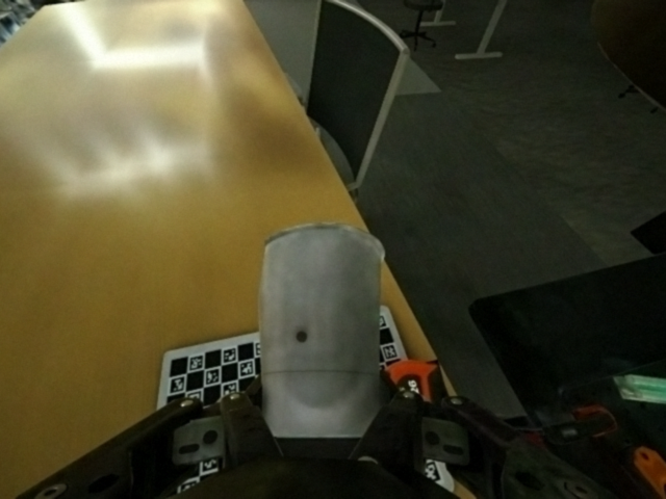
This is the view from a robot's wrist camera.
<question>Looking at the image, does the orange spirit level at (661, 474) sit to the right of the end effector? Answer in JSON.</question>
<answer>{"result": true}</answer>
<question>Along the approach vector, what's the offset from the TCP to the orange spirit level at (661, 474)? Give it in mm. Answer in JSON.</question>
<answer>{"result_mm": 132}</answer>
